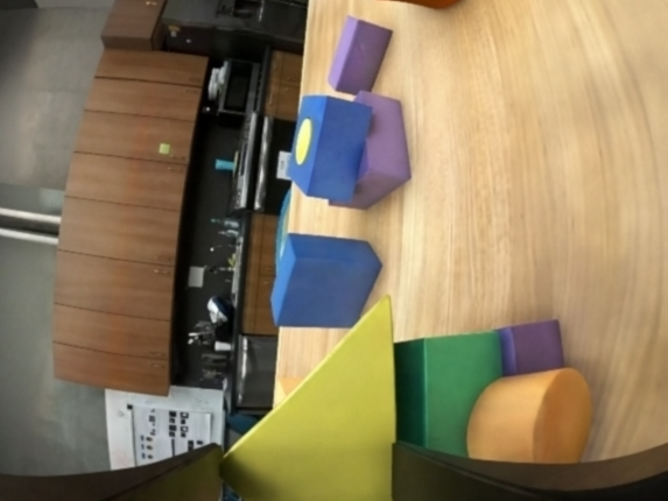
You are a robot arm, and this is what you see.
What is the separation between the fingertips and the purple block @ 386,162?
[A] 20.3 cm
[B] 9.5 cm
[A]
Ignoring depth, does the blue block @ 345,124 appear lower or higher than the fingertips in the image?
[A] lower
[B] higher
[B]
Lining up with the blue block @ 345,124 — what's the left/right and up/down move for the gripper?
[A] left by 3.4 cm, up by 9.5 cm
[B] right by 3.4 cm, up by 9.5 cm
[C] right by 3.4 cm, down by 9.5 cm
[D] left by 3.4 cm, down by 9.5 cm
[B]
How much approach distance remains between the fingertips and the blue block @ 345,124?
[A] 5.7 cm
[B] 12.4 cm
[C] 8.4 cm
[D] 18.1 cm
[D]
